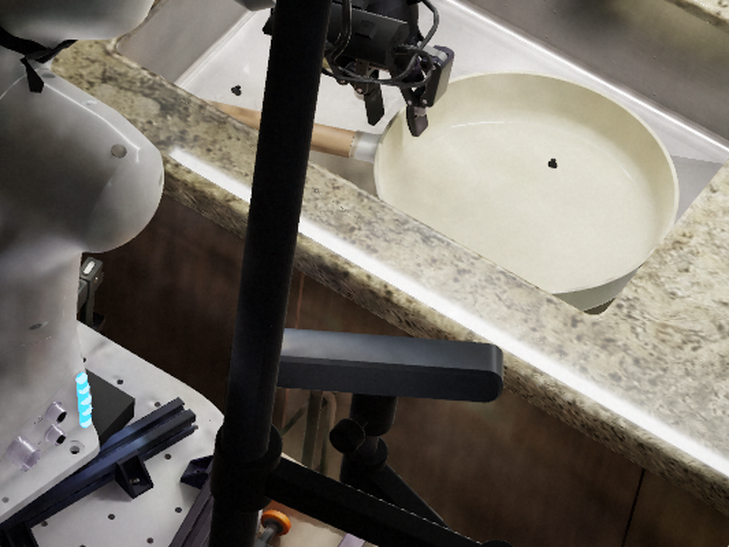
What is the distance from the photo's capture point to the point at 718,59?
3146mm

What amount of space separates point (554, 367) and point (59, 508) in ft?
1.44

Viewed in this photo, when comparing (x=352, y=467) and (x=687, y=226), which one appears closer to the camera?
(x=352, y=467)

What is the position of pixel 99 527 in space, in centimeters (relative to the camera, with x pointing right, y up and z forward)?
(-22.2, -21.2, 275.1)

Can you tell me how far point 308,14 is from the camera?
2.02 m

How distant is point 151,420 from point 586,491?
1.315ft

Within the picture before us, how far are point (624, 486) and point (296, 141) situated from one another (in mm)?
861

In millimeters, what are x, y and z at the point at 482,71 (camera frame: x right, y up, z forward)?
(114, 195, 3176)

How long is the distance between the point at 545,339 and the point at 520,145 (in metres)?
0.40

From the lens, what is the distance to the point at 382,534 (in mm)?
2359

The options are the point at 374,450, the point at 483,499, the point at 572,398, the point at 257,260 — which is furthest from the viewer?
the point at 483,499

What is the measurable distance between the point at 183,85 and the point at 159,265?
214 mm

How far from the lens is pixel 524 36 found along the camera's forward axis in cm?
327.2

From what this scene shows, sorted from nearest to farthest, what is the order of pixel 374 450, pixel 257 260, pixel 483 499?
pixel 257 260
pixel 374 450
pixel 483 499

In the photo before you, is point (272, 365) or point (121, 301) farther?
point (121, 301)

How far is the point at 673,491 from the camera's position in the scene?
2.85 m

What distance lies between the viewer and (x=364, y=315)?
9.627 feet

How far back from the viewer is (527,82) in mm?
3186

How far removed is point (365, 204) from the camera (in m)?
2.91

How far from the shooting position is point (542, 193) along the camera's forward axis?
3.15m

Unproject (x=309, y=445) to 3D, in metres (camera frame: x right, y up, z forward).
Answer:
(-0.051, -0.159, 3.047)

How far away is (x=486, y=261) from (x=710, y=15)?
39.5 centimetres

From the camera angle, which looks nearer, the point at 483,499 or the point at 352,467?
the point at 352,467
